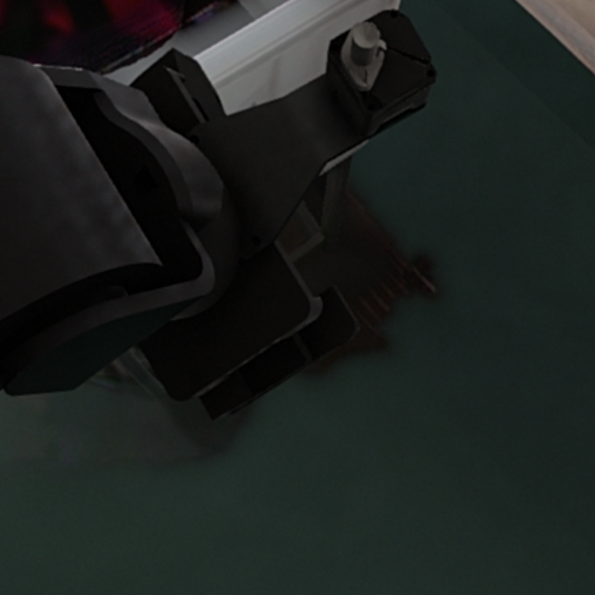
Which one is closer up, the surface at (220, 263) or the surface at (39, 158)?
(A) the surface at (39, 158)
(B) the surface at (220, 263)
(A) the surface at (39, 158)
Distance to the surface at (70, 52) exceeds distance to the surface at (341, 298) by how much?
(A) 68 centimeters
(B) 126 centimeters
(A) 68 centimeters
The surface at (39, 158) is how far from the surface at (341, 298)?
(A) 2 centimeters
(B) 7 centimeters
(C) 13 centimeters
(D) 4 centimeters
(C) 13 centimeters
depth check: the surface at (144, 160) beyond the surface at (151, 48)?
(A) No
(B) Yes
(A) No
